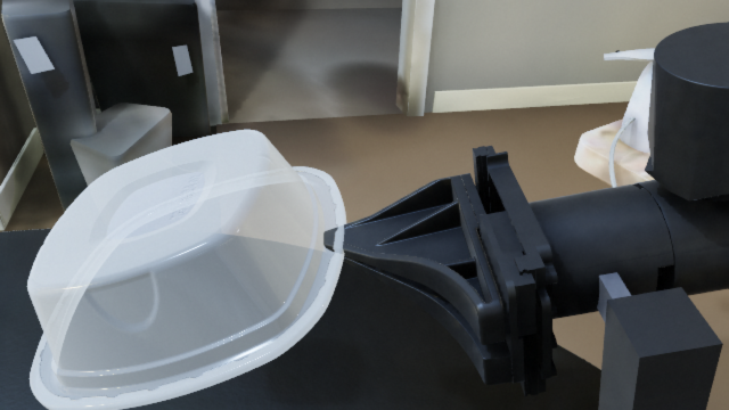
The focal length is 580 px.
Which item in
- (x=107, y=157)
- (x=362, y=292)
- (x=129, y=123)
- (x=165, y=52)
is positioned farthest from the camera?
(x=165, y=52)

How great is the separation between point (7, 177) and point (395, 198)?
3.929 ft

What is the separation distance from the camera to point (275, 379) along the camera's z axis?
39.8cm

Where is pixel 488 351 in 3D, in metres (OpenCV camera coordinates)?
(0.053, 0.063, 0.251)

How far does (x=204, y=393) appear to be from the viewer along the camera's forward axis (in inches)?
15.19

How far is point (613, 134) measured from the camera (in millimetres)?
587

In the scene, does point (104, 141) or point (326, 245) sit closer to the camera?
point (326, 245)

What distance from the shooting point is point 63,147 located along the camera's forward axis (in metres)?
1.567

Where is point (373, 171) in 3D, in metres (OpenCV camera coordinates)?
(0.030, -0.120, 2.077)

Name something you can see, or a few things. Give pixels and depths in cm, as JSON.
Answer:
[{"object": "clear lunchbox", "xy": [112, 267], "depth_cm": 26.8}]

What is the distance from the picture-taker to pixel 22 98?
6.332 feet

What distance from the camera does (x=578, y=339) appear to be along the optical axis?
1462 mm

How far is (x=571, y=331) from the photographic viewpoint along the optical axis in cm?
148.4

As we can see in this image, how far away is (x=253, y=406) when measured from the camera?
38.0 cm

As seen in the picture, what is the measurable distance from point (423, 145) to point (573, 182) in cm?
56.7

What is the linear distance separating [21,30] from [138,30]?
62.2 cm

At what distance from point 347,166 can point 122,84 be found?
851 mm

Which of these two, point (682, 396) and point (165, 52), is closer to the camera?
point (682, 396)
